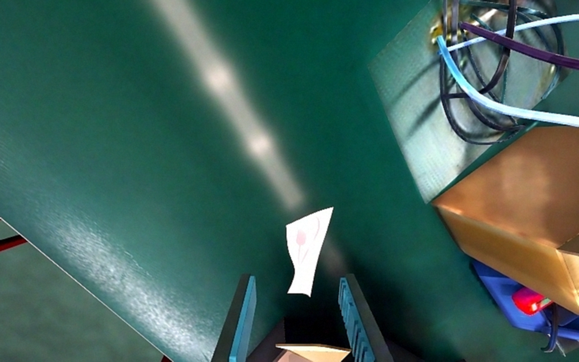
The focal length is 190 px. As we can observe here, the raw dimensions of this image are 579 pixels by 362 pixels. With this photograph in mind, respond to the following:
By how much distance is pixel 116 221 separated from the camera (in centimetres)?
18.3

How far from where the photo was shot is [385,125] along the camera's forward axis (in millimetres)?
182

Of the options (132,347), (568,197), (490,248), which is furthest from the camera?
(132,347)

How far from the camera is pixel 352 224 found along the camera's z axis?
0.207m

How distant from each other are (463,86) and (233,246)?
0.229 meters

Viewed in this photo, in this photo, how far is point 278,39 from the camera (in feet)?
0.509

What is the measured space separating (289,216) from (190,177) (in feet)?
0.334

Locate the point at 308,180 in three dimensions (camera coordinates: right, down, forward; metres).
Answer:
(0.019, 0.000, 0.190)

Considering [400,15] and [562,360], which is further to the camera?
[562,360]

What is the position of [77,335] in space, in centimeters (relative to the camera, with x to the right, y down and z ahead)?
(-121.4, 88.6, 109.7)

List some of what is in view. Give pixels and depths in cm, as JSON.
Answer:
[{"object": "plastic packet", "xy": [301, 240], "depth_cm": 19.6}]

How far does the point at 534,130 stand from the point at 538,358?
0.381 metres

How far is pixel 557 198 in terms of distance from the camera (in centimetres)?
13.9

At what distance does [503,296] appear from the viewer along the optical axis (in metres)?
0.222

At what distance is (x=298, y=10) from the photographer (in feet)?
0.495

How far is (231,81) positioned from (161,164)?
0.314 ft

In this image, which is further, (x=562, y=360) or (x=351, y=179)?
(x=562, y=360)

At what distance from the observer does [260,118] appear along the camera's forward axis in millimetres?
170
